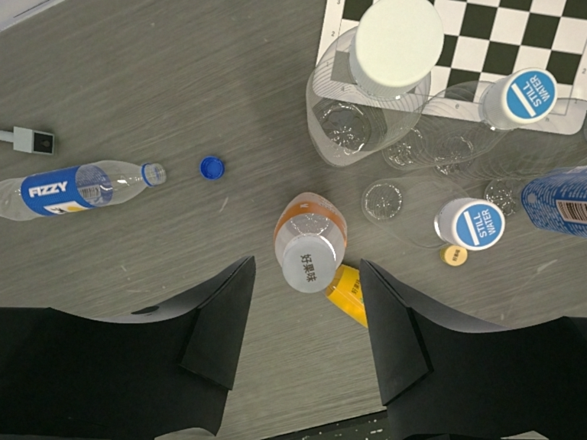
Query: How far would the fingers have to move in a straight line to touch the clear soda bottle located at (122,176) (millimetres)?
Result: about 293 mm
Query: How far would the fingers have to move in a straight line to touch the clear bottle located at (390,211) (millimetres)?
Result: about 111 mm
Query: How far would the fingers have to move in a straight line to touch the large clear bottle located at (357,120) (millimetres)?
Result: about 91 mm
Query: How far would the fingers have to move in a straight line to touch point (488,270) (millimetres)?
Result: about 340 mm
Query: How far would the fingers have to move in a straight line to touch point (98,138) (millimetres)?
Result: about 386 mm
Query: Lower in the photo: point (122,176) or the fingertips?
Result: the fingertips
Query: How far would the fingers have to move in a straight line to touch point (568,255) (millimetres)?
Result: about 413 mm
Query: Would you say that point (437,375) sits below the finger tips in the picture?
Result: yes
